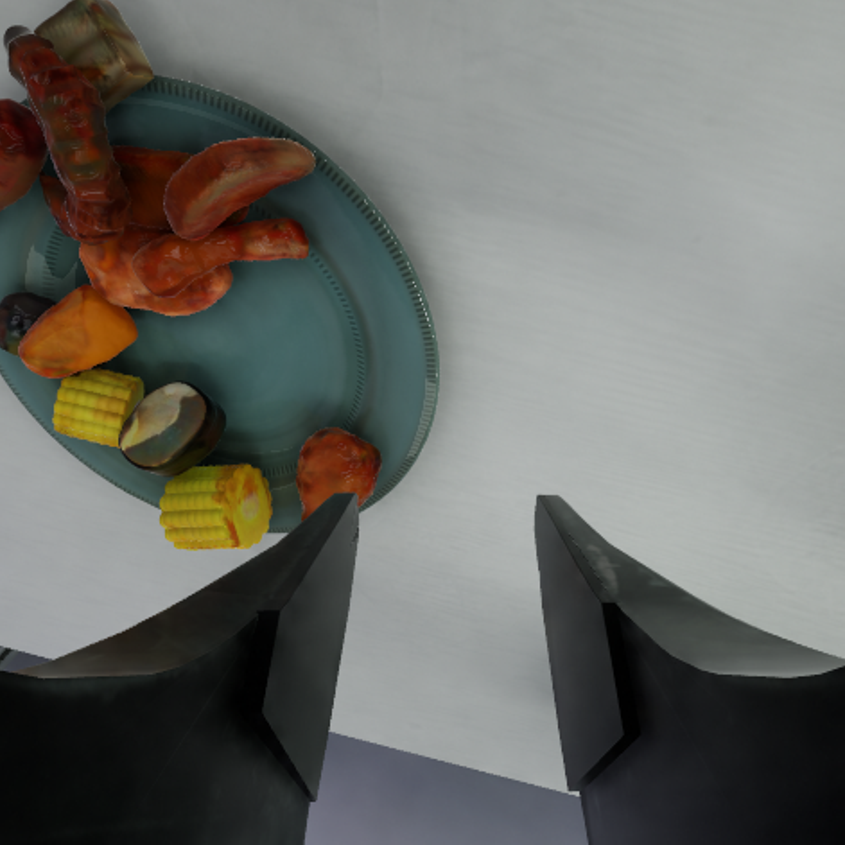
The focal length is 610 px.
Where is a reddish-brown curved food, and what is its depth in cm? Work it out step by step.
Location: (243, 173)
Edge pixels: (167, 216), (291, 139)
Apparent span = sqrt((291 - 167)^2 + (216 - 139)^2) = 146 px
Actual span ≈ 5.1 cm
Distance from the camera = focal length * actual span / apparent span = 610 * 5.1 / 146 = 21.3 cm
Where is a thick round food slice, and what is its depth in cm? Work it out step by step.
Location: (178, 409)
Edge pixels: (136, 466), (208, 394)
Apparent span = sqrt((208 - 136)^2 + (466 - 394)^2) = 102 px
Actual span ≈ 4.6 cm
Distance from the camera = focal length * actual span / apparent span = 610 * 4.6 / 102 = 27.5 cm
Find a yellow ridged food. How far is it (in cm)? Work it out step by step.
Location: (196, 496)
Edge pixels: (214, 466), (217, 548)
Apparent span = sqrt((217 - 214)^2 + (548 - 466)^2) = 82 px
Actual span ≈ 4.0 cm
Distance from the camera = focal length * actual span / apparent span = 610 * 4.0 / 82 = 29.8 cm
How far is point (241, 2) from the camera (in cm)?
22.5
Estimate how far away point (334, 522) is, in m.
0.117
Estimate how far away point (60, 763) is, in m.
0.040
